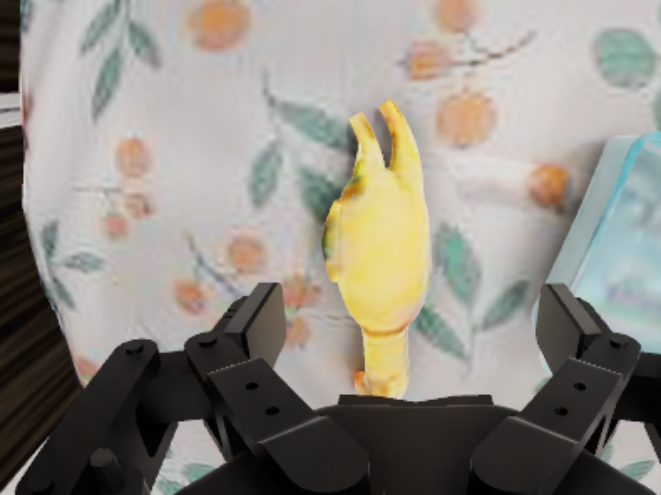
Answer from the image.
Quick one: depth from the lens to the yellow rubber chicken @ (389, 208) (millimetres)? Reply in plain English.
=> The yellow rubber chicken @ (389, 208) is at a depth of 178 millimetres.
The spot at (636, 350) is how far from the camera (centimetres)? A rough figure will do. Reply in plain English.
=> The distance from the camera to the spot at (636, 350) is 9 centimetres.
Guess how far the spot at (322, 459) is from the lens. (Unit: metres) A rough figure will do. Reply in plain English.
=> Along the camera's viewing axis, the spot at (322, 459) is 0.06 metres out.
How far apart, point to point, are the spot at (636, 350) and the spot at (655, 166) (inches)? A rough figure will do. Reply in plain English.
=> Measured in 3D, the distance from the spot at (636, 350) to the spot at (655, 166) is 6 inches.
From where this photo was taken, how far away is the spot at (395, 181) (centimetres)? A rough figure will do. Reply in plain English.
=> The spot at (395, 181) sits 18 centimetres from the camera.
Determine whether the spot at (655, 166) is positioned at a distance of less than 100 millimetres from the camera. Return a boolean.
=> False
